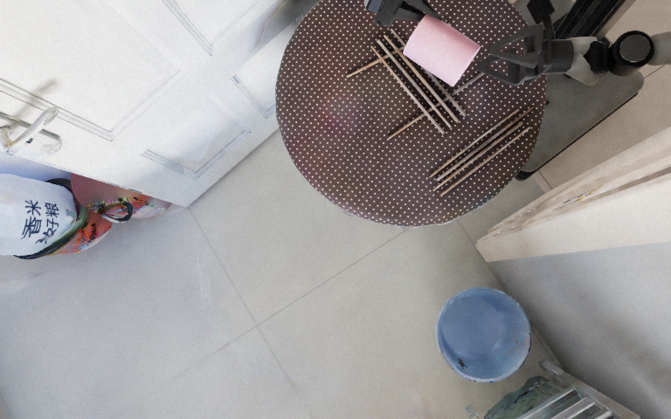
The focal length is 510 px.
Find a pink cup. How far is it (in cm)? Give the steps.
Position in the image: (449, 45)
Opposite edges: (414, 31), (467, 67)
Size in the image = √((467 - 414)² + (67 - 31)²) = 64 px
True size ≈ 11.0 cm
Depth = focal length · true size / size in the image = 510 · 11.0 / 64 = 87.7 cm
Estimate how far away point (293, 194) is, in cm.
187.0
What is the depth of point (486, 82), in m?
1.106
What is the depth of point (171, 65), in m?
1.192
